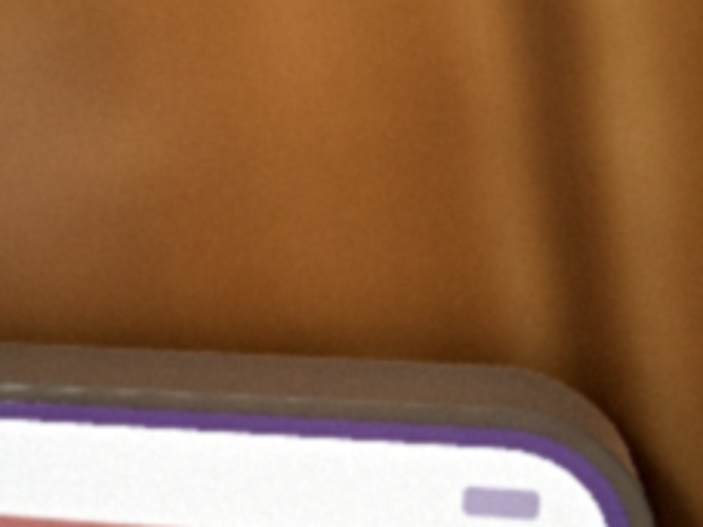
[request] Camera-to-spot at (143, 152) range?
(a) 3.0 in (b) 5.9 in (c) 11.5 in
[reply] a
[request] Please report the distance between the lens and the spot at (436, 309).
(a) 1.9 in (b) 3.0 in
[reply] b
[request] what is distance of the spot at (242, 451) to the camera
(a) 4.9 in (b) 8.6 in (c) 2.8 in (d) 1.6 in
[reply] c
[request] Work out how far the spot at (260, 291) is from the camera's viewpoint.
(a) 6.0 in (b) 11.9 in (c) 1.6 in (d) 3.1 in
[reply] d
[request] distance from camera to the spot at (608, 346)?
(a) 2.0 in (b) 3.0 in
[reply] b
